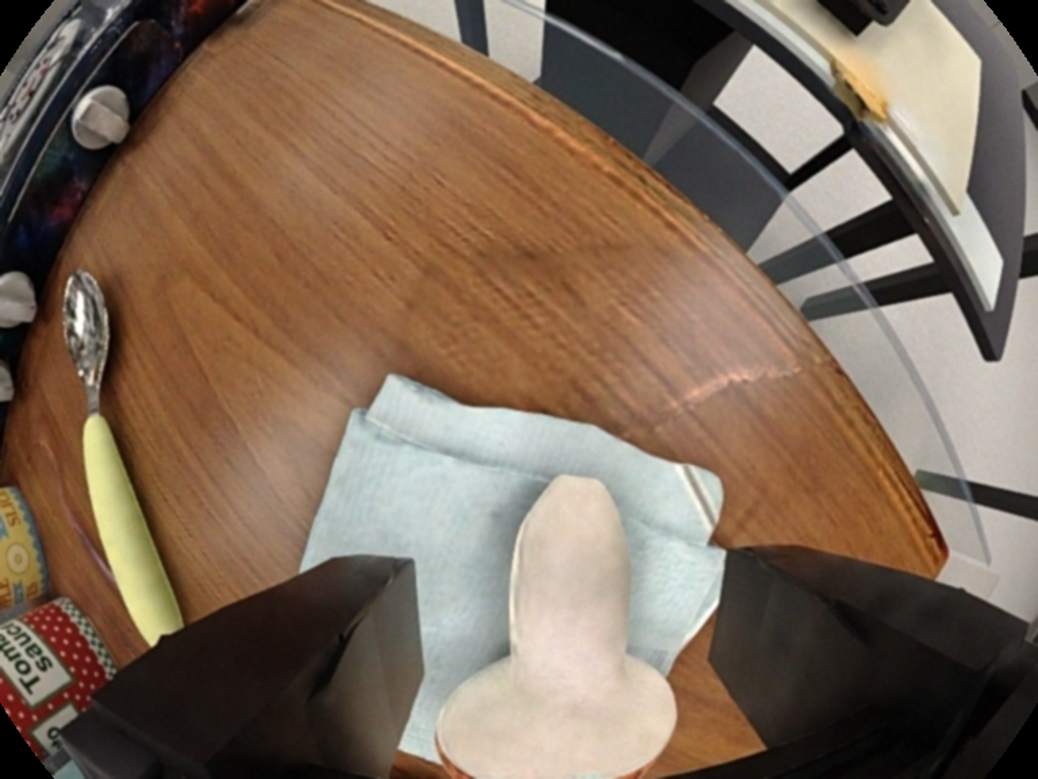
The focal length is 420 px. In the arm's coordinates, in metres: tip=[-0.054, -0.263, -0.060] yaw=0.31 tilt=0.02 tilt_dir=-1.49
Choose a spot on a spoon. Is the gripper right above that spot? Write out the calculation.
Spoon: pixel (139, 567)
Spot straight below the gripper: (567, 591)
Error right in the image ≈ -0.140 m
Error up in the image ≈ -0.023 m, after correcting for the viewing angle (in raw pixels, the point is above the landing spot)
Image right, in the arm's axes = (cos(yaw), sin(yaw)) = (cos(0.31), sin(0.31)) = (0.952, 0.305)
Image up, in the arm's axes = (-sin(yaw), cos(yaw)) = (-0.305, 0.952)
Move = error right · image right + error up · image up = -0.140 · (0.952, 0.305) + (-0.023) · (-0.305, 0.952) = (-0.126, -0.065) m
Target = tip + move = (-0.054, -0.263) + (-0.126, -0.065) = (-0.180, -0.328) m
Length of the move = √((-0.126)² + (-0.065)²) = 0.142 m
Lined up (within 0.02 m)? 0.142 ≥ 0.02, so no
